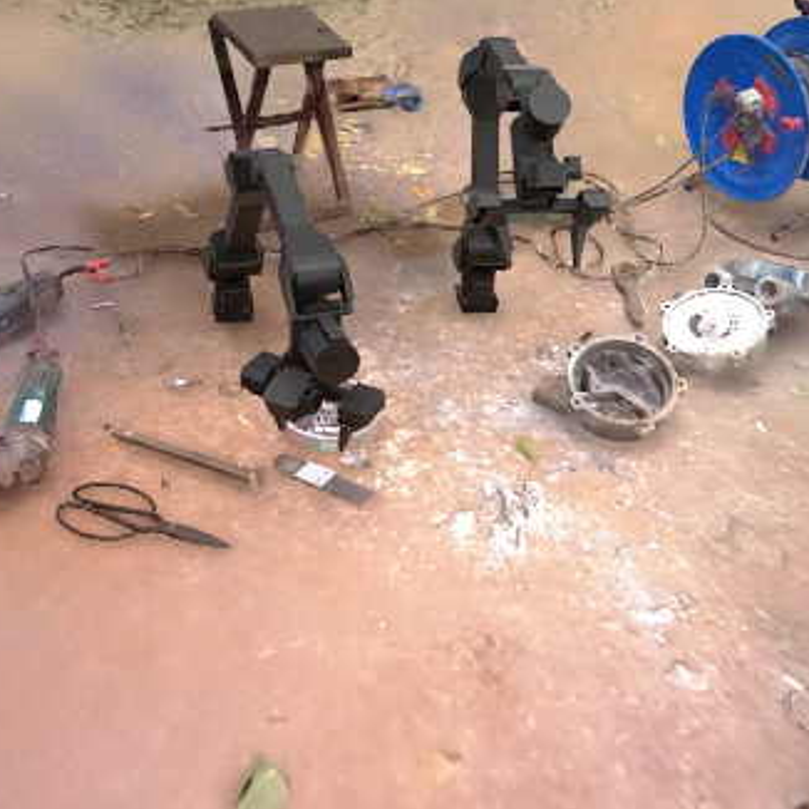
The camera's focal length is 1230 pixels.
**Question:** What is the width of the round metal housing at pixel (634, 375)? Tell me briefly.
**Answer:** About 0.18 m.

